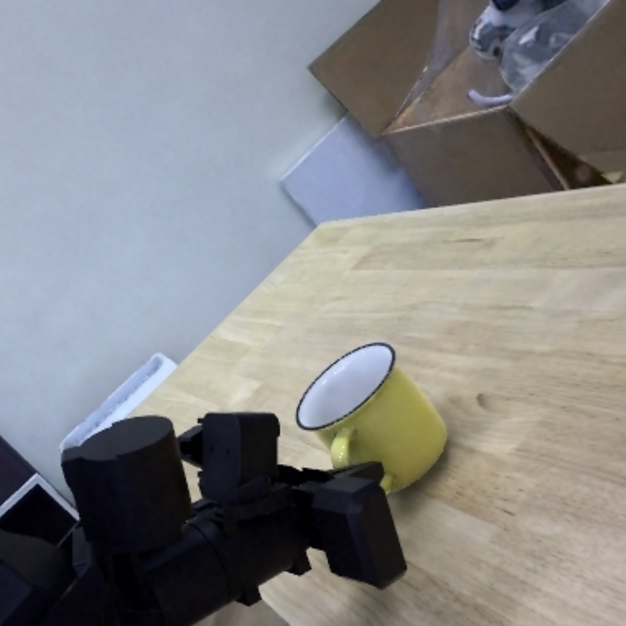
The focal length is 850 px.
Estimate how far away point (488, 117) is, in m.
1.885
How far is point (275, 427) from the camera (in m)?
0.541
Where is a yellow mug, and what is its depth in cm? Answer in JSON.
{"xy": [384, 422], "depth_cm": 63.6}
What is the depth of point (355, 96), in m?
2.348
